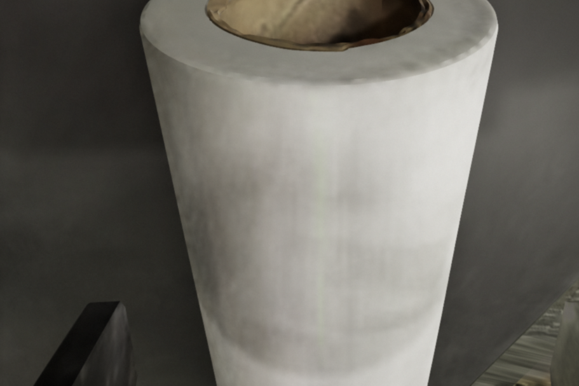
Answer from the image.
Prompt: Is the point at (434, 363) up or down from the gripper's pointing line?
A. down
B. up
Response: A

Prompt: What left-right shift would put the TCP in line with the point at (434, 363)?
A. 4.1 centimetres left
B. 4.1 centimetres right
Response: B

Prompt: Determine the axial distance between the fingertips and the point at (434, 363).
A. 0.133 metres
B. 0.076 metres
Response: B

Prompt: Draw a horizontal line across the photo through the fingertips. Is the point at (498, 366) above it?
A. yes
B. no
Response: B

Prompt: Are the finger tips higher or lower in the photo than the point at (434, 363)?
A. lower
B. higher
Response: B

